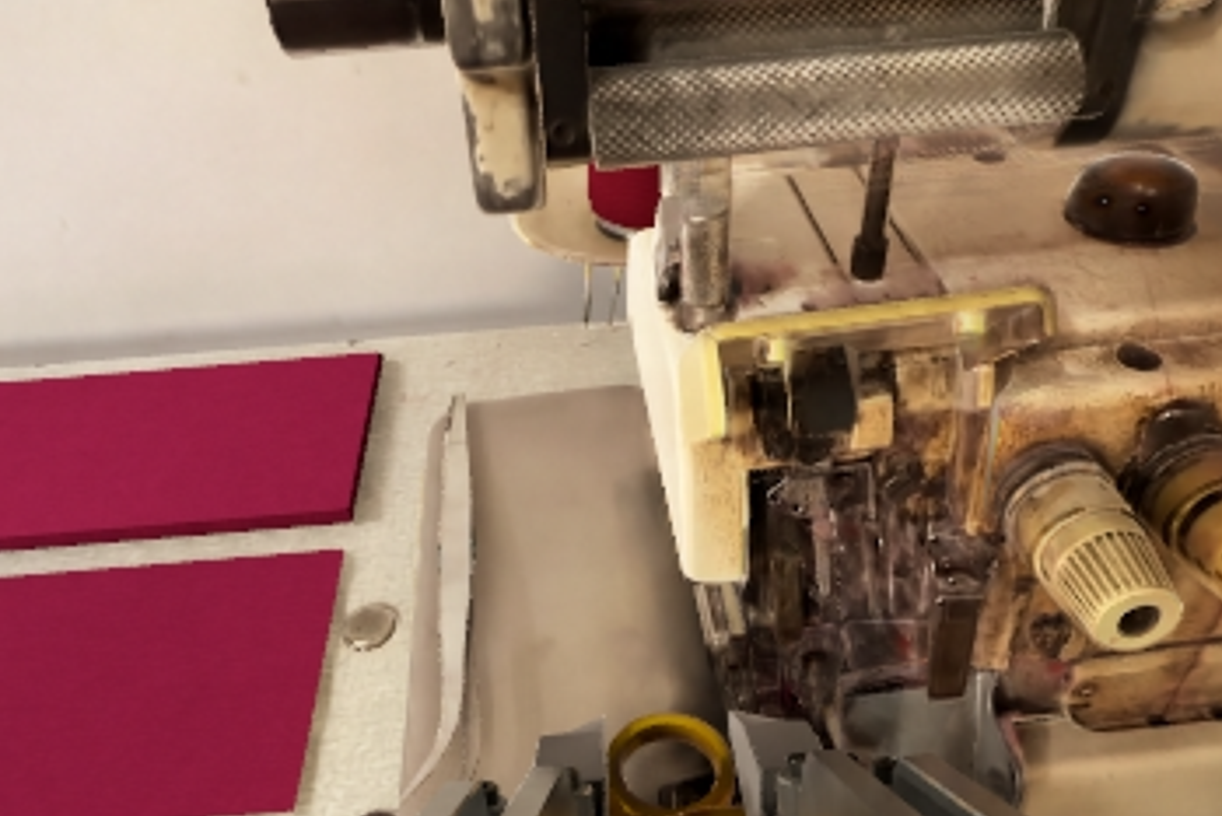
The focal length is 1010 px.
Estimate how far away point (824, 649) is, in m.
0.225
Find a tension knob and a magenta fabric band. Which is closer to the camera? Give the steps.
Tension knob: pixel (1115, 579), depth ≈ 17.0 cm
Magenta fabric band: pixel (155, 698), depth ≈ 36.4 cm
Compare the depths: 17.0 < 36.4
Answer: tension knob
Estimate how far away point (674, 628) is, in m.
0.270
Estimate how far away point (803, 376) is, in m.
0.177
